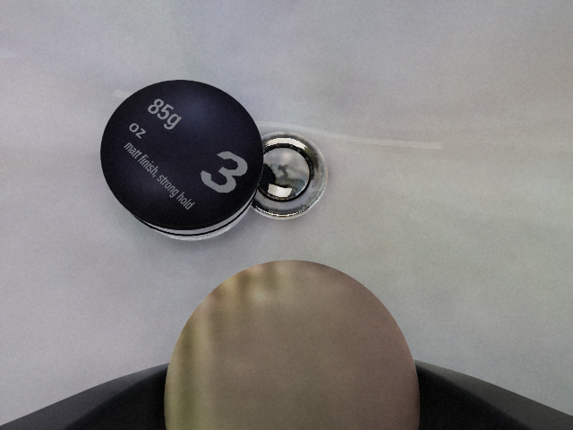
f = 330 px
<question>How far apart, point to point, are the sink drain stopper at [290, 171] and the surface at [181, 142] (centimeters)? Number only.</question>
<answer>7.0</answer>
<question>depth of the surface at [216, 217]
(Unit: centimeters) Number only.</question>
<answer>14.5</answer>
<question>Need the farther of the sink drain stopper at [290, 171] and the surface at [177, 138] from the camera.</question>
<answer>sink drain stopper at [290, 171]</answer>
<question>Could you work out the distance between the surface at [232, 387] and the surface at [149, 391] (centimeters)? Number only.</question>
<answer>2.2</answer>
